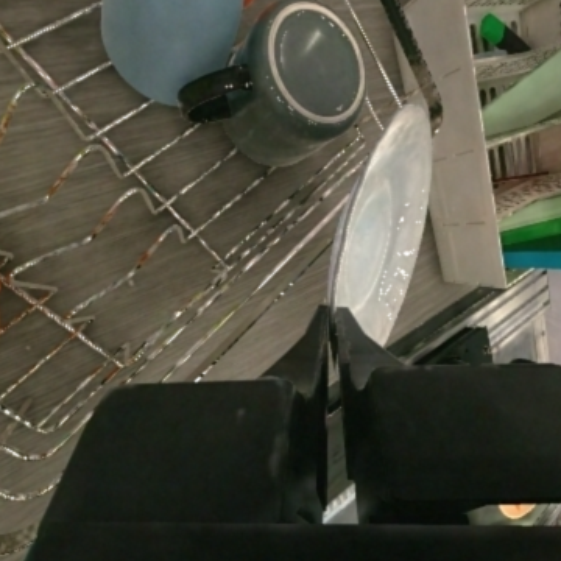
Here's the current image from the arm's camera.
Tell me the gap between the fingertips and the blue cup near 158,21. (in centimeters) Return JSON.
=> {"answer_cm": 17.1}
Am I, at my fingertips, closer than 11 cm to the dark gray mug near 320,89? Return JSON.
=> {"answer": false}
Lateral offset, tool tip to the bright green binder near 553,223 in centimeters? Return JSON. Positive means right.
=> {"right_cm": 22.3}
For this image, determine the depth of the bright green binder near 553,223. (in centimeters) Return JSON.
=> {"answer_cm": 32.6}
